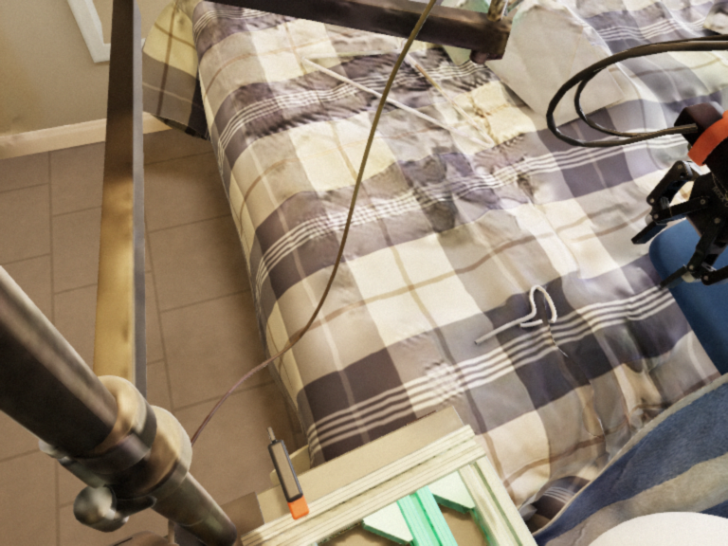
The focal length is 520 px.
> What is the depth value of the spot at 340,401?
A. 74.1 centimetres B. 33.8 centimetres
A
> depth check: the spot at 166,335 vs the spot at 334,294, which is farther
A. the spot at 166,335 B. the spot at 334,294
A
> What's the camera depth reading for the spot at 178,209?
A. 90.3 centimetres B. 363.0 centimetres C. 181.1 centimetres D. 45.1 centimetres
C
